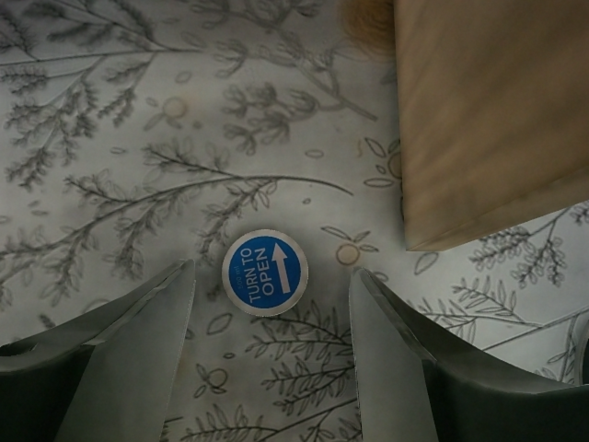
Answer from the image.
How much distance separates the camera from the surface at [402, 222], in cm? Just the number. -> 16.8
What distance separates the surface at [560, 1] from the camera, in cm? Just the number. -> 7.0
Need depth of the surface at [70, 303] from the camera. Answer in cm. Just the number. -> 16.1
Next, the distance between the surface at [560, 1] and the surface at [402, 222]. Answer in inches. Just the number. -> 4.1
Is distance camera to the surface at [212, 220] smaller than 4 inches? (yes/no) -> No
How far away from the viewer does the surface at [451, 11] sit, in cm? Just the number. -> 11.7
